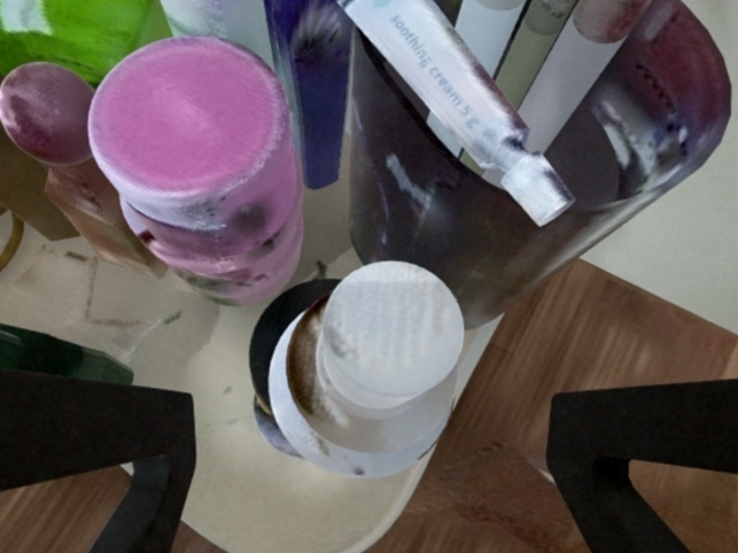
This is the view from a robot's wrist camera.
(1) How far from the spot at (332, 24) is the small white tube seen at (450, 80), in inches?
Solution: 2.9 inches
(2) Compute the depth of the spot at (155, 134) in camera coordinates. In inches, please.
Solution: 5.7 inches
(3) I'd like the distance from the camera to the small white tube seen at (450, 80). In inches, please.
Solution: 5.0 inches
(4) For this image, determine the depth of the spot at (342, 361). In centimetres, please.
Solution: 5.1 centimetres
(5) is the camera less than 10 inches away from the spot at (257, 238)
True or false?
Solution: true
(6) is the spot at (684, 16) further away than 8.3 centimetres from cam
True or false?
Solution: true
